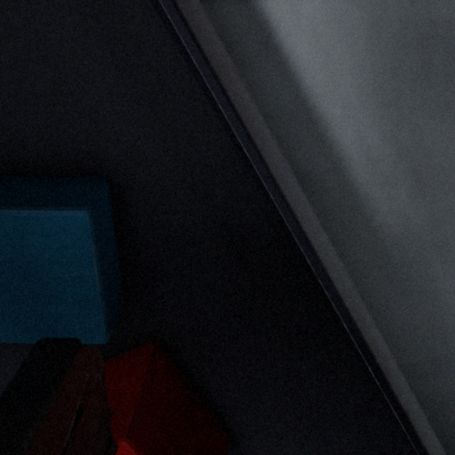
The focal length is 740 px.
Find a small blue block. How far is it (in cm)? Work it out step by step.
Position in the image: (60, 243)
Endpoints: (20, 176), (20, 343)
Span in the image = 343 - 176 = 167 px
Real span: about 3.0 cm
Depth = focal length * real span / span in the image = 740 * 3.0 / 167 = 13.3 cm
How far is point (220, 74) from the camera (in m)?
0.091
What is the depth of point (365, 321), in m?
0.123
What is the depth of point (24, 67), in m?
0.124
